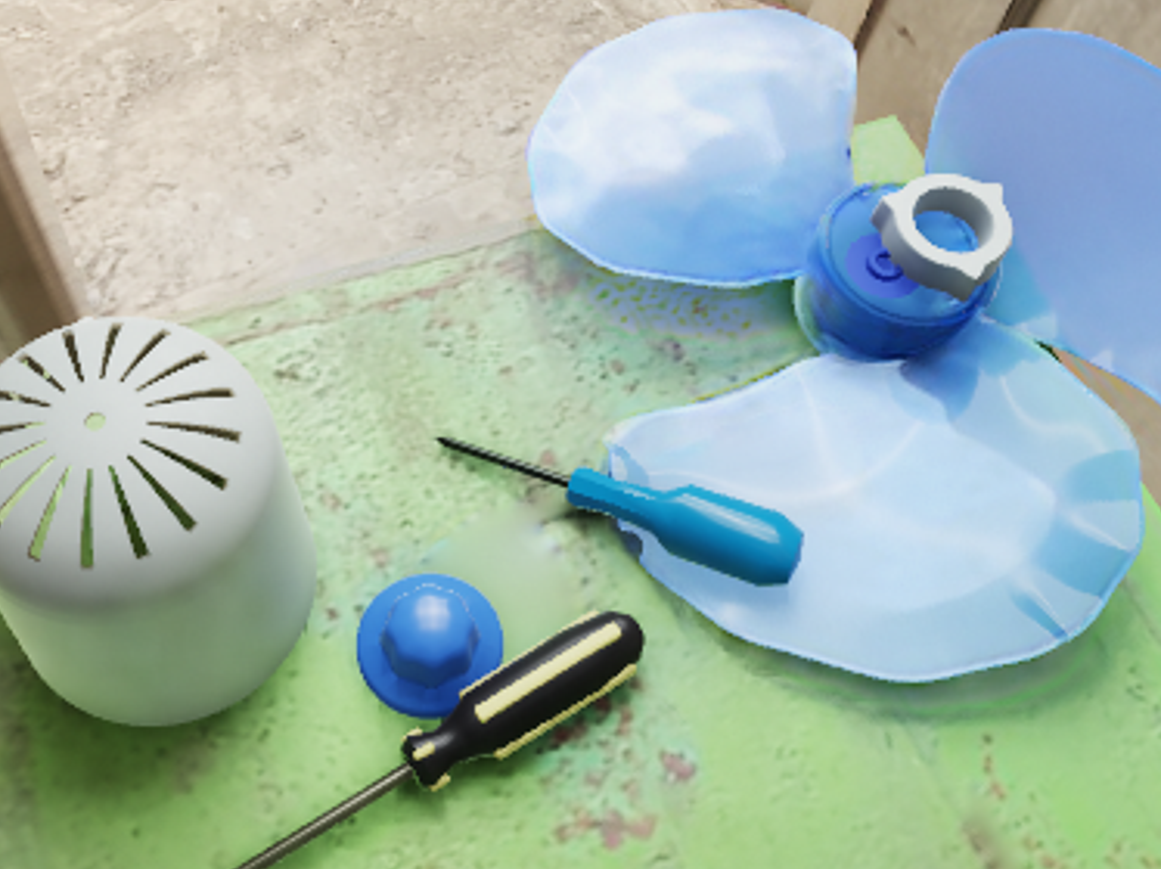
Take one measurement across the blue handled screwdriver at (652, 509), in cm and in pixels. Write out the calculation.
True span ≈ 15.2 cm
Edges: (434, 437), (800, 559)
Span in pixels = √((800 − 434)² + (559 − 437)²) = 386 px
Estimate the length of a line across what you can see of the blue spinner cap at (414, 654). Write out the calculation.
True span ≈ 5.5 cm
Edges: (374, 694), (478, 591)
Span in pixels = √((478 − 374)² + (694 − 591)²) = 146 px
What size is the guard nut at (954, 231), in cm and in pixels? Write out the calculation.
True span ≈ 5.3 cm
Edges: (882, 195), (1005, 257)
Span in pixels = √((1005 − 882)² + (257 − 195)²) = 138 px
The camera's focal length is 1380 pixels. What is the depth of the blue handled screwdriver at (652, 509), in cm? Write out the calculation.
Depth = focal length × true span ÷ span in pixels = 1380 × 15.2 ÷ 386 = 54.3 cm
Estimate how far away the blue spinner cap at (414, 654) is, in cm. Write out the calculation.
Depth = focal length × true span ÷ span in pixels = 1380 × 5.5 ÷ 146 = 52.0 cm
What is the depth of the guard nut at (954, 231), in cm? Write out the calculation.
Depth = focal length × true span ÷ span in pixels = 1380 × 5.3 ÷ 138 = 53.0 cm
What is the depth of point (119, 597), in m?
0.416
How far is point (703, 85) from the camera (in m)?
0.648
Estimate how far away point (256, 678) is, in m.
0.508
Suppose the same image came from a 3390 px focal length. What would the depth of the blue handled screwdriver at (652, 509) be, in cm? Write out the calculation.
Depth = focal length × true span ÷ span in pixels = 3390 × 15.2 ÷ 386 = 133.5 cm
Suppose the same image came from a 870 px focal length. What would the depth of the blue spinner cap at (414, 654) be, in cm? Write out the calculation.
Depth = focal length × true span ÷ span in pixels = 870 × 5.5 ÷ 146 = 32.8 cm
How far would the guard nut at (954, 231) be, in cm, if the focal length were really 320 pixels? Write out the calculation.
Depth = focal length × true span ÷ span in pixels = 320 × 5.3 ÷ 138 = 12.3 cm
